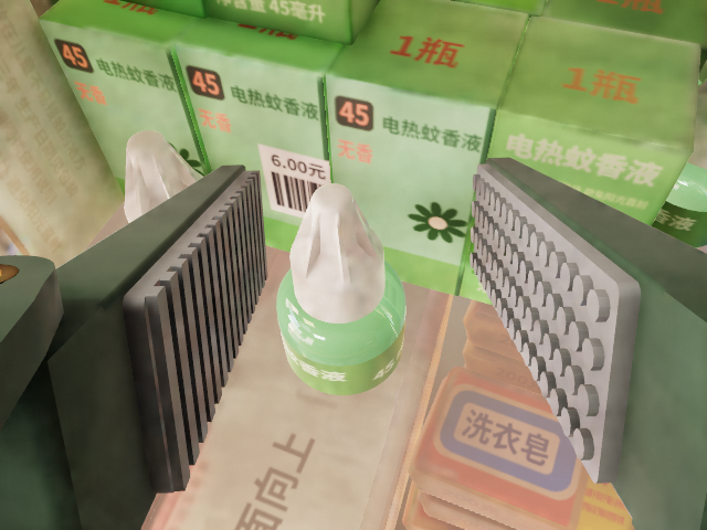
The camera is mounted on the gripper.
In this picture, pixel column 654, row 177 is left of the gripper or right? Right
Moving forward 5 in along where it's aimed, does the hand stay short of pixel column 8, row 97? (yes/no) No
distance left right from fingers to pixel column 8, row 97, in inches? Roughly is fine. Left by 4 in
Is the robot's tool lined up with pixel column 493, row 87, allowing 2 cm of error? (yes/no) No
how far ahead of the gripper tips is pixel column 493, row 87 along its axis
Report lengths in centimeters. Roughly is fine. About 5 cm
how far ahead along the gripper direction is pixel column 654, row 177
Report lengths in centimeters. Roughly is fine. About 4 cm
